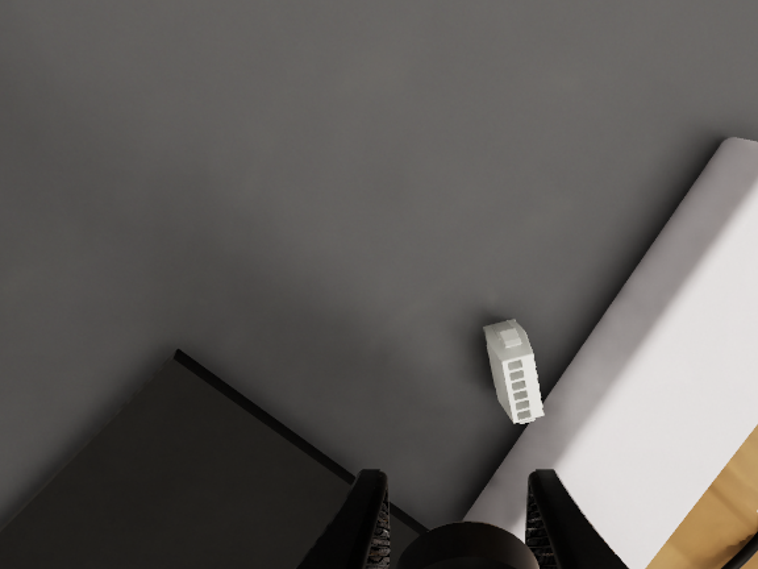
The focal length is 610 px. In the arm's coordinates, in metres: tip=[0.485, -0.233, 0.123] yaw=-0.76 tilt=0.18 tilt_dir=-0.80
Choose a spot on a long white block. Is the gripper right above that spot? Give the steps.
Long white block: pixel (684, 406)
Where the gripper would land: (419, 367)
Offset right in the image ~ 0.079 m
Offset up in the image ~ -0.005 m
Image right, in the arm's axes = (cos(yaw), sin(yaw)) = (cos(-0.76), sin(-0.76)) = (0.725, -0.689)
Image up, in the arm's axes = (-sin(yaw), cos(yaw)) = (0.689, 0.725)
Move = offset right * image right + offset up * image up = 0.079 * (0.725, -0.689) + (-0.005) * (0.689, 0.725) = (0.054, -0.058) m
Target = tip + move = (0.485, -0.233) + (0.054, -0.058) = (0.539, -0.291) m
Length of the move = sqrt(0.054**2 + (-0.058)**2) = 0.079 m
Lined up (within 0.02 m)? 0.079 >= 0.02, so no
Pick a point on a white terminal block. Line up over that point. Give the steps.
White terminal block: pixel (508, 336)
Where the gripper would land: (419, 367)
Offset right in the image ~ 0.025 m
Offset up in the image ~ 0.018 m
Image right, in the arm's axes = (cos(yaw), sin(yaw)) = (cos(-0.76), sin(-0.76)) = (0.725, -0.689)
Image up, in the arm's axes = (-sin(yaw), cos(yaw)) = (0.689, 0.725)
Move = offset right * image right + offset up * image up = 0.025 * (0.725, -0.689) + 0.018 * (0.689, 0.725) = (0.031, -0.004) m
Target = tip + move = (0.485, -0.233) + (0.031, -0.004) = (0.516, -0.237) m
Length of the move = sqrt(0.031**2 + (-0.004)**2) = 0.031 m
Lined up before moving (within 0.02 m)? 0.031 >= 0.02, so no
